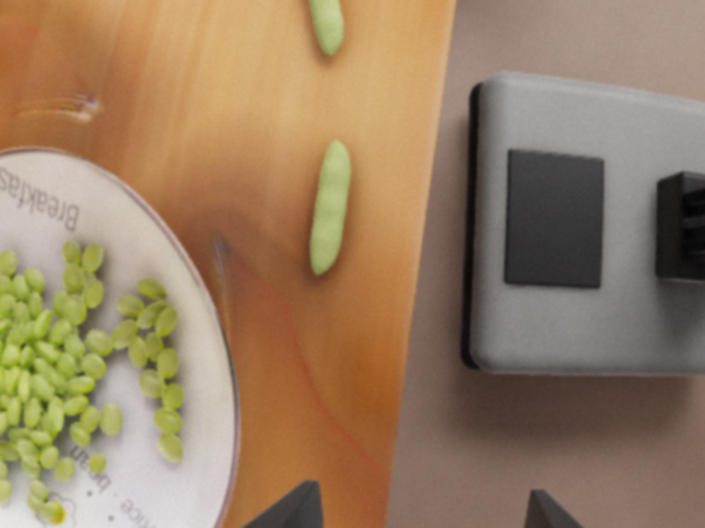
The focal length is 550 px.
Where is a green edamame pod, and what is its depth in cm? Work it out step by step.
Pixel: (333, 162)
Opposite edges: (321, 272), (339, 142)
Span in the image = √((339 − 321)² + (272 − 142)²) = 131 px
True span ≈ 5.3 cm
Depth = focal length × true span ÷ span in the image = 550 × 5.3 ÷ 131 = 22.3 cm
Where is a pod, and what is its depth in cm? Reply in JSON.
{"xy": [326, 31], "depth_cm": 20.5}
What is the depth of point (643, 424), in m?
1.023
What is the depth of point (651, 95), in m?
0.790
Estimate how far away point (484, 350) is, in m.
0.807
